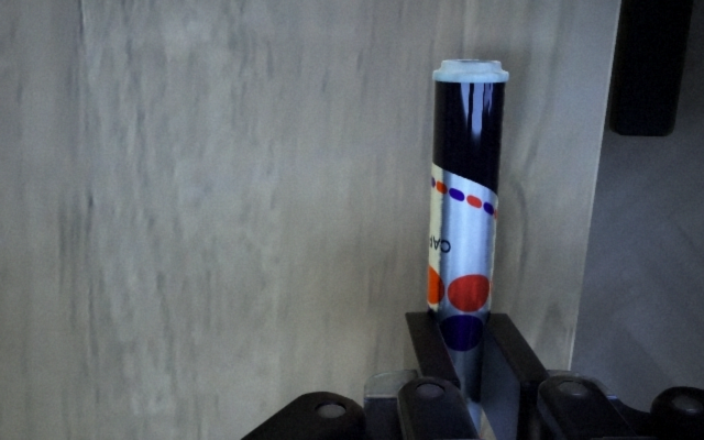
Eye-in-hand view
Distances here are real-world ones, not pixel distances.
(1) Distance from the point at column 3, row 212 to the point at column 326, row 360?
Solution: ~99 mm
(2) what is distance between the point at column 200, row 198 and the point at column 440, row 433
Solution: ~103 mm
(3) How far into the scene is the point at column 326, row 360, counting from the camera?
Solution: ~203 mm
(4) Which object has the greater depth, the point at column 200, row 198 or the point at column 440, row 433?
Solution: the point at column 200, row 198
